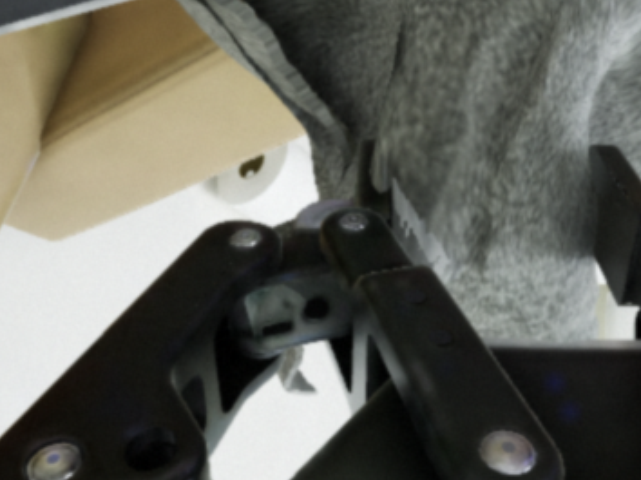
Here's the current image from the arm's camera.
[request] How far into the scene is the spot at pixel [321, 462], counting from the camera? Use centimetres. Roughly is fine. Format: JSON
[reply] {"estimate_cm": 8}
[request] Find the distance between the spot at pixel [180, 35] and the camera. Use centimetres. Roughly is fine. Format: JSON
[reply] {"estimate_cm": 43}
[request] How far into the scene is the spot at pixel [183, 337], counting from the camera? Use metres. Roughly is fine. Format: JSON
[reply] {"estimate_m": 0.10}
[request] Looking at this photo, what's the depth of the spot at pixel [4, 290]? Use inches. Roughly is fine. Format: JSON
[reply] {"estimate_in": 26}
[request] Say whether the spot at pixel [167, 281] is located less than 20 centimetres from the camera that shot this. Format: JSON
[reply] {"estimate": true}
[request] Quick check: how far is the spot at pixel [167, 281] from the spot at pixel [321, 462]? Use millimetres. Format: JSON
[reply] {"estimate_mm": 40}
